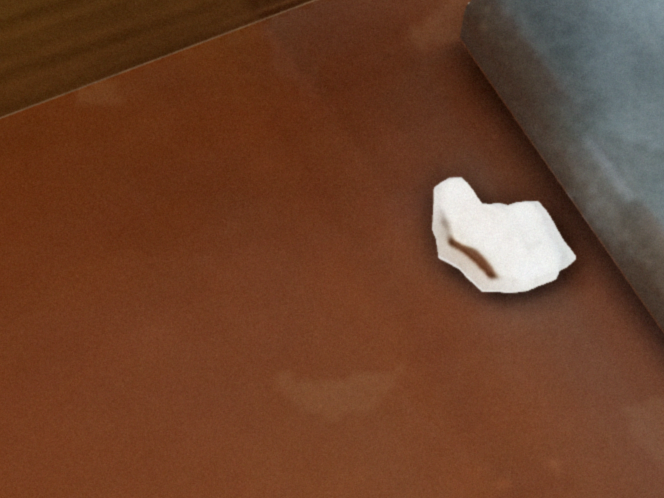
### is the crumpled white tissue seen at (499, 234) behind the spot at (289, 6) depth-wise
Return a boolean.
False

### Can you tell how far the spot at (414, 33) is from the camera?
About 37.0 cm.

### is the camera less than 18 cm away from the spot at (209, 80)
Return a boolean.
False

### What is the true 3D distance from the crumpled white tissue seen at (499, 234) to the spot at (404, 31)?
I get 9.0 cm.

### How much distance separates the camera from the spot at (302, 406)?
30.4 cm or so.

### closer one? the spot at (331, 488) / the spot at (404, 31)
The spot at (331, 488), it seems.

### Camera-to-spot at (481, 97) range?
Somewhere near 35.7 cm.

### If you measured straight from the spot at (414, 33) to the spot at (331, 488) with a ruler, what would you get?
Approximately 16.0 cm.

